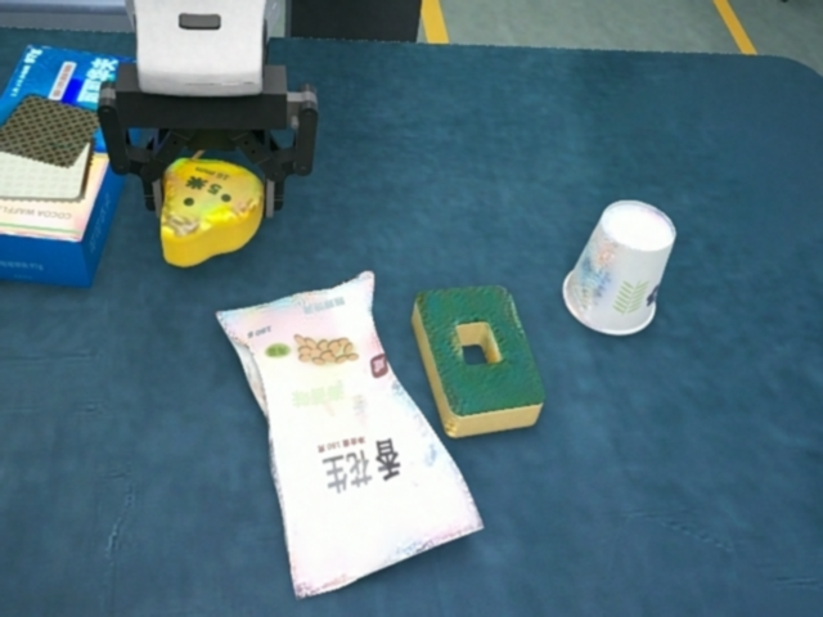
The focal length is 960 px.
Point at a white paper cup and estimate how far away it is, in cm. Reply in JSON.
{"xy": [612, 283], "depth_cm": 70.9}
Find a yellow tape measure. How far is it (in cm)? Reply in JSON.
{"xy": [192, 233], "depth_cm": 64.3}
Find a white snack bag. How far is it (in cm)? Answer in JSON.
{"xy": [334, 477], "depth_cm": 60.2}
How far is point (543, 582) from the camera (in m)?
0.606
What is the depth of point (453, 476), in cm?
60.1
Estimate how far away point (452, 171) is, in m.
0.841
